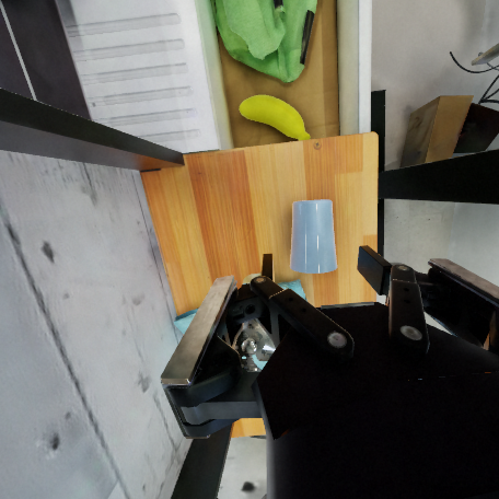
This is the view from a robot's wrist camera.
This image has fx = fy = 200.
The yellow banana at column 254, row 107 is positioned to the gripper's left.
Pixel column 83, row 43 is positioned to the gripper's left.
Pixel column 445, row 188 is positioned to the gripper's right.
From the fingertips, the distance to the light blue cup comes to 0.8 in.
